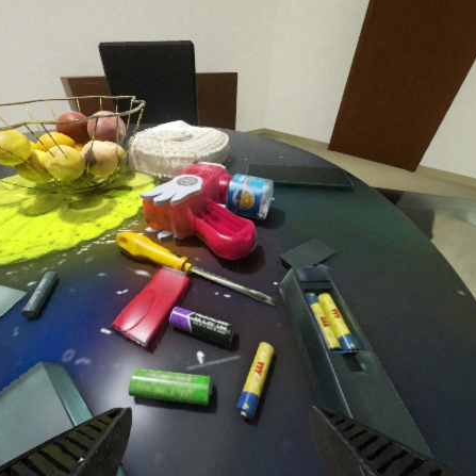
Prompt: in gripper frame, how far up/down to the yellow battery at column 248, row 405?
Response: Down: 1.3 inches

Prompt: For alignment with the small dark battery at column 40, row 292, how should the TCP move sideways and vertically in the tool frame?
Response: Left: 6.1 inches; up: 0.6 inches

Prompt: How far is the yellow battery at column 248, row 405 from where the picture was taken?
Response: Around 5.0 inches

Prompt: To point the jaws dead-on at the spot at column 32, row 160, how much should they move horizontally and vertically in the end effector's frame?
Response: Left: 10.1 inches; up: 6.7 inches

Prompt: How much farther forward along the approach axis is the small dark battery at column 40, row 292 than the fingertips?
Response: Around 4.3 inches

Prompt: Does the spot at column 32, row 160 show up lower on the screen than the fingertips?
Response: No

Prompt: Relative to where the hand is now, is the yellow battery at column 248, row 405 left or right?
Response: Right

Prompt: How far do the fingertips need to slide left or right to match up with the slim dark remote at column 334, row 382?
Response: Right: 2.6 inches

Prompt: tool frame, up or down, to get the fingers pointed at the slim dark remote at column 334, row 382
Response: Down

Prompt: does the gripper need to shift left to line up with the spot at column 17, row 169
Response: Yes

